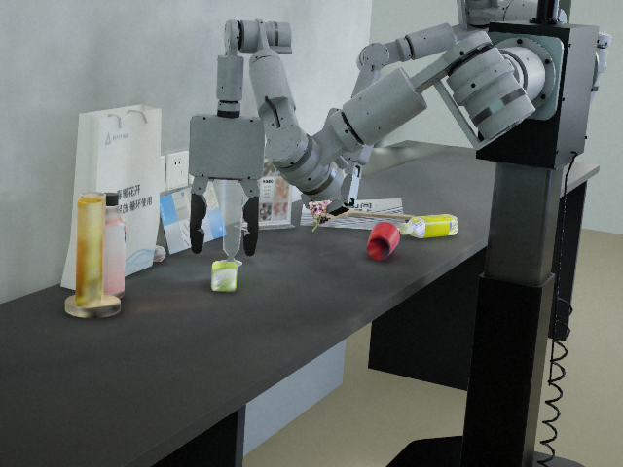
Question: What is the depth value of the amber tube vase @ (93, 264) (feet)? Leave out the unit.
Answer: 6.6

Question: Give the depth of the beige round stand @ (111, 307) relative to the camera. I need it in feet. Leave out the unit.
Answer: 6.8

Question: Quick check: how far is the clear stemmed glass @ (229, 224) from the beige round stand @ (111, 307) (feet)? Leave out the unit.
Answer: 1.5

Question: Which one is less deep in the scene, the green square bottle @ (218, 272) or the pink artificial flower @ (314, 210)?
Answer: green square bottle

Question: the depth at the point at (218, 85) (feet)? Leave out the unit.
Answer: 7.1

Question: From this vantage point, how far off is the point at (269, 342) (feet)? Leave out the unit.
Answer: 6.5

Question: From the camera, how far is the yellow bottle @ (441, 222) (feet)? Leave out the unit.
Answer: 9.4

